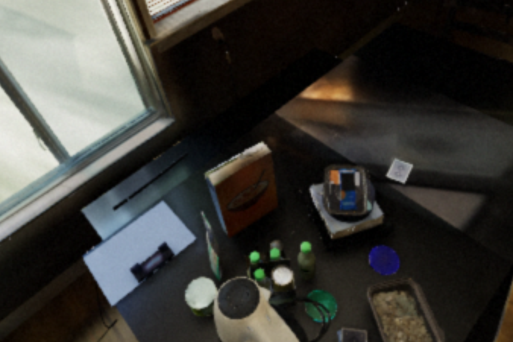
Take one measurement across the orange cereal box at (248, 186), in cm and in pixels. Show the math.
True size ≈ 19.7 cm
Endpoints: (215, 206), (273, 173)
Size in pixels = √((273 - 215)² + (206 - 173)²) = 67 px
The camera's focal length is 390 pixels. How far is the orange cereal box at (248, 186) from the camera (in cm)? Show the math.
Distance from the camera = focal length · true size / size in pixels = 390 · 19.7 / 67 = 114.7 cm
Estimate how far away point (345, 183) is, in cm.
117.6
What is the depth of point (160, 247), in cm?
119.5
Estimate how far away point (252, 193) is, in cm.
117.4
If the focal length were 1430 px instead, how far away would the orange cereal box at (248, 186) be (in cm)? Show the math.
Distance from the camera = focal length · true size / size in pixels = 1430 · 19.7 / 67 = 420.5 cm
